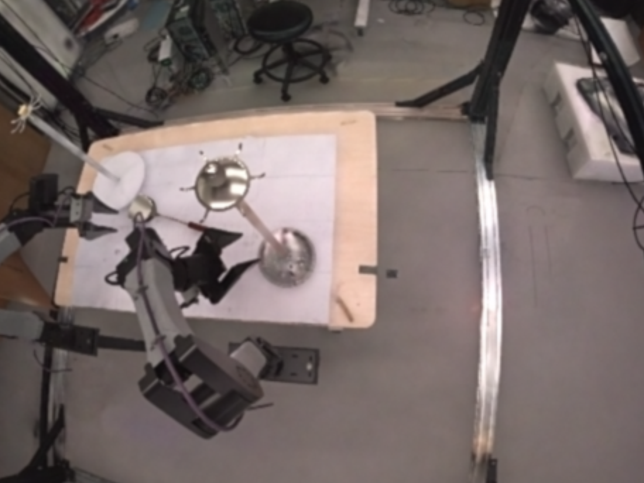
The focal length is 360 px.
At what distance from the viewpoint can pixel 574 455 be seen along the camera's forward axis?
1115 mm

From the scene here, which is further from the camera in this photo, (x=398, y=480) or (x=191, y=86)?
(x=191, y=86)

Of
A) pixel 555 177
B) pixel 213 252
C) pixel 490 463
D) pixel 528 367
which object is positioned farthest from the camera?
pixel 555 177

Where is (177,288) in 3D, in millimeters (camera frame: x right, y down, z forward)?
(-250, 79, 592)

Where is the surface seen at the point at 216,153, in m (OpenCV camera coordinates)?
(-0.295, -0.253, 0.984)

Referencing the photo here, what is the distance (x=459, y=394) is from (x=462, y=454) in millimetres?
251

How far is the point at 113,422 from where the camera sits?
1.412m

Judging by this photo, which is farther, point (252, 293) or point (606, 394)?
point (606, 394)

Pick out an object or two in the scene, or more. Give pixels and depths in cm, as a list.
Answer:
- silver spatula (150,205): 95.5 cm
- metal stand (216,181): 46.3 cm
- white stand (120,181): 99.4 cm
- black stool (287,20): 140.6 cm

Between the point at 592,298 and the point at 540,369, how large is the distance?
0.417 m

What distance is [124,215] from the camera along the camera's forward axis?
38.10 inches

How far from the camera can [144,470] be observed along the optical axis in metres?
1.325

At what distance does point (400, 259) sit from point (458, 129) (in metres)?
0.722

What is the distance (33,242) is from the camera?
1.808 m

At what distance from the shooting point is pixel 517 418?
121.5cm

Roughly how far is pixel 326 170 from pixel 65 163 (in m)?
2.006

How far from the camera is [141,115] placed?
1944 mm

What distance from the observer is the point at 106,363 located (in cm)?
150.7
